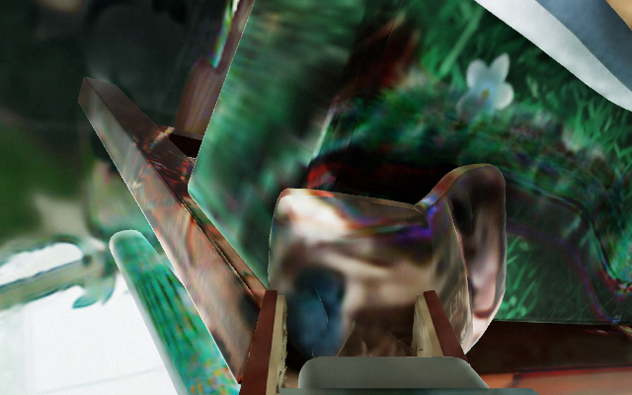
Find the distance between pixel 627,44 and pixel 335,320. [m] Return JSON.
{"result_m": 0.146}

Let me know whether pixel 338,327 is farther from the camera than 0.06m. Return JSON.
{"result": true}

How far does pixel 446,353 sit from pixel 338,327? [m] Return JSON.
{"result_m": 0.031}

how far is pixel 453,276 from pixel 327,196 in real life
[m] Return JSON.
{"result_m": 0.051}

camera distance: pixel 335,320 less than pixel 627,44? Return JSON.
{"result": true}

